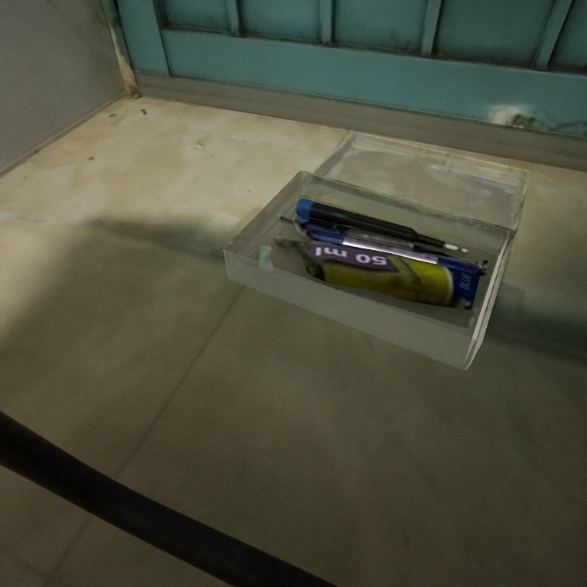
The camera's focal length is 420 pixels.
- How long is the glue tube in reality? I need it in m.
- 0.125 meters.
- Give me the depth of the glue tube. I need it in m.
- 0.280 meters.
